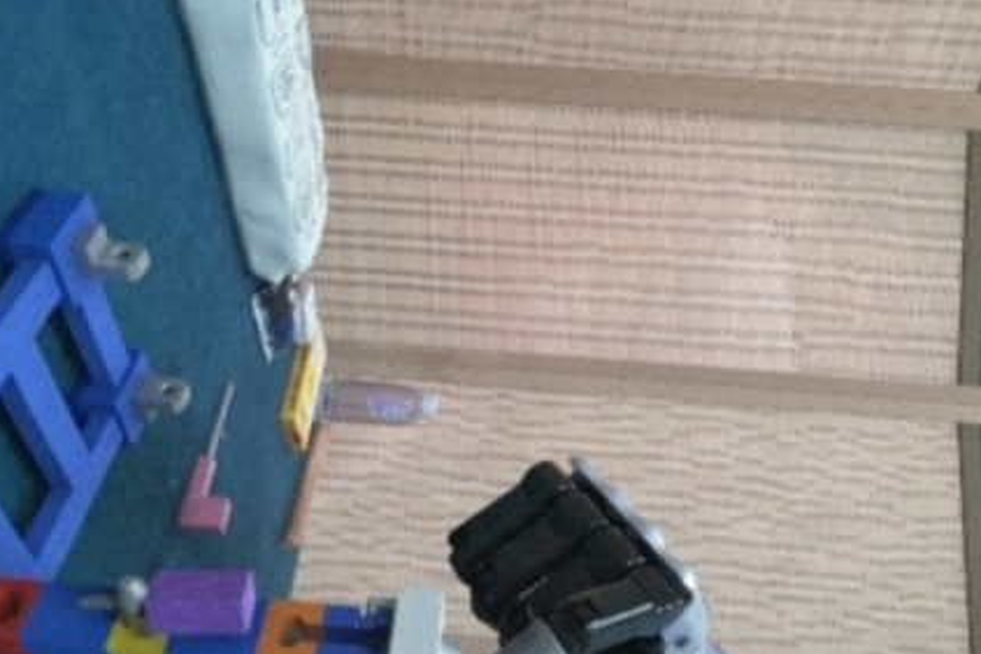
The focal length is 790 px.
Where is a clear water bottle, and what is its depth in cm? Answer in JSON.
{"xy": [389, 410], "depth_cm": 106.4}
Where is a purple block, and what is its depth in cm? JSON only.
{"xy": [173, 592], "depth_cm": 23.5}
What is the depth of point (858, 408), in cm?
130.0
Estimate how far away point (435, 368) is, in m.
1.327
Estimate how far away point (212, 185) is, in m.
0.655
